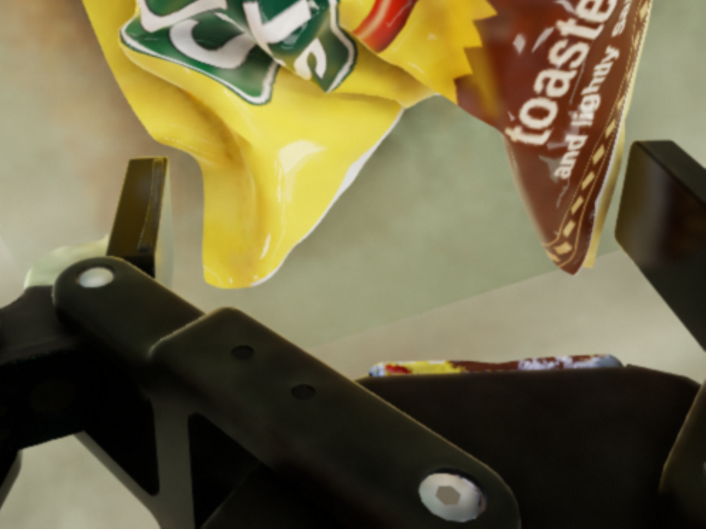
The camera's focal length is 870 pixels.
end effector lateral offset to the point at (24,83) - left: 8 cm
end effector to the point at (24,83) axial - 3 cm
